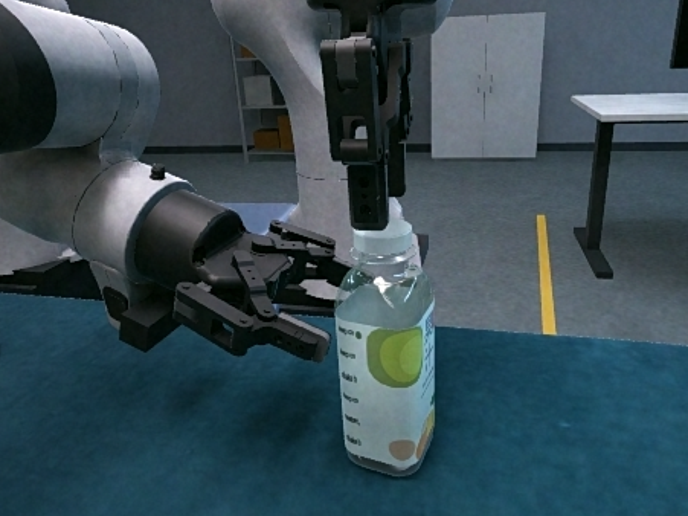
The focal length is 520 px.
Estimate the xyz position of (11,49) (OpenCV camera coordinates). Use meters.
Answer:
(-0.187, -0.118, 0.301)

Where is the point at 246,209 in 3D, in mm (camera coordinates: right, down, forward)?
(-167, -85, 914)

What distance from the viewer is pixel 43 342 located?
601 mm

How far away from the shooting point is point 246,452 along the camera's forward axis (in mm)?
421

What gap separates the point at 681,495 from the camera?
34.9 centimetres

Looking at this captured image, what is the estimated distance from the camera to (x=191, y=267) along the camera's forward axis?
0.375 metres

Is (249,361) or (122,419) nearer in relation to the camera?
(122,419)

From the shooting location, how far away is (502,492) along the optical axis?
0.365 m

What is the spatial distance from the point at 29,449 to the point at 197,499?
0.163 metres

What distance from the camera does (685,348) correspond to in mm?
500

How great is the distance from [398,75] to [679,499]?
33.3 cm

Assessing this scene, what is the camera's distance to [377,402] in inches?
14.15

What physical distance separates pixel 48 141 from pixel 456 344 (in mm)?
399

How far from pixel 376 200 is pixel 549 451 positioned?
25.0 centimetres

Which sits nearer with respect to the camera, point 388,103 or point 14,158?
point 388,103

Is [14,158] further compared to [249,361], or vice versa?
[249,361]

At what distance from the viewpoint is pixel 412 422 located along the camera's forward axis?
360mm

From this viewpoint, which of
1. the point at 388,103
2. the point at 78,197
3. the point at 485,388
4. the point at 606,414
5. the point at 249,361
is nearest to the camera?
the point at 388,103

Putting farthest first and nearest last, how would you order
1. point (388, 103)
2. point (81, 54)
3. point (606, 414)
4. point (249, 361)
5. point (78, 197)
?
1. point (249, 361)
2. point (606, 414)
3. point (78, 197)
4. point (81, 54)
5. point (388, 103)

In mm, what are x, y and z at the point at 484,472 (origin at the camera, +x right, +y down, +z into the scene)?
(103, 155, 382)

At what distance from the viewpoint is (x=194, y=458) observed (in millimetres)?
420

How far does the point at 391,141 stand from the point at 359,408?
0.609ft

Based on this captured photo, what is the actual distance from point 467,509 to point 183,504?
19.6 centimetres
